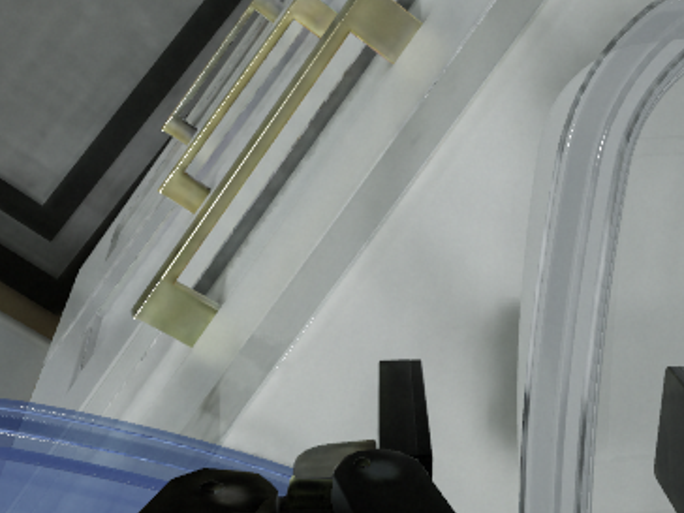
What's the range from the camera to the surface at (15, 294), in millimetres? About 1150 millimetres.
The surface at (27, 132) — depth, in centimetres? About 109.8 centimetres.
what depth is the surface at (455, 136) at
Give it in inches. About 8.2 inches.
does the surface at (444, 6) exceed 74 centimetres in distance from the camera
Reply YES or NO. NO.
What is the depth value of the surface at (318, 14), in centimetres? About 56.3 centimetres.
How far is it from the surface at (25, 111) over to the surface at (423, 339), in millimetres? About 966 millimetres.
